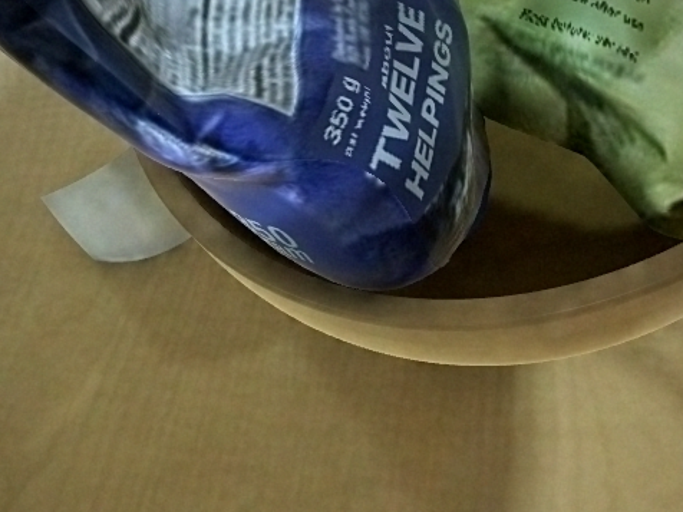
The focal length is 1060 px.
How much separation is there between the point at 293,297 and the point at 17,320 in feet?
0.758

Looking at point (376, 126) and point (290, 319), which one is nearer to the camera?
point (376, 126)

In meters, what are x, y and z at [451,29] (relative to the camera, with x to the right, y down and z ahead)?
(0.034, -0.071, 0.335)

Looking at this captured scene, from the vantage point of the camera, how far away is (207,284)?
1.624 feet

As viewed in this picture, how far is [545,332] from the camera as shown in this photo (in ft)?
1.036

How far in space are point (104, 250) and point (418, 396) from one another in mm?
170

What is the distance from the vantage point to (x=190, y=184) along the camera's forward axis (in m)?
0.387

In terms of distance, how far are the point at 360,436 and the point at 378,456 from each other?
12 mm

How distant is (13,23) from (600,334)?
195 mm

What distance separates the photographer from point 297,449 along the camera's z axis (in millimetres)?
445

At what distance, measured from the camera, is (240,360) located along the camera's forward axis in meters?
0.472

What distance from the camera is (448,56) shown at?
323mm

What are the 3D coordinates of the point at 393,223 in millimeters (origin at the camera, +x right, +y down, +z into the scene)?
(14, -9, 295)

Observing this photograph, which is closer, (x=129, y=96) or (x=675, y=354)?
(x=129, y=96)

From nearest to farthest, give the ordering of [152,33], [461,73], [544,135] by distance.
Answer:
1. [152,33]
2. [461,73]
3. [544,135]

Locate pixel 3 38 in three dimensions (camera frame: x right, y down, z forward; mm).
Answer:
(-70, -45, 220)

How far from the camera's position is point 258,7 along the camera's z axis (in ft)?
0.923

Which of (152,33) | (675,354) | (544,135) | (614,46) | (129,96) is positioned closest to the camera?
(129,96)

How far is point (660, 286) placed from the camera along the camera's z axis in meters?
0.303

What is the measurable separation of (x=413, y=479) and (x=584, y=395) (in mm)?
76

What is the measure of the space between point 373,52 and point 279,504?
21.8cm

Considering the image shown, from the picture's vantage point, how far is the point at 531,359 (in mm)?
344
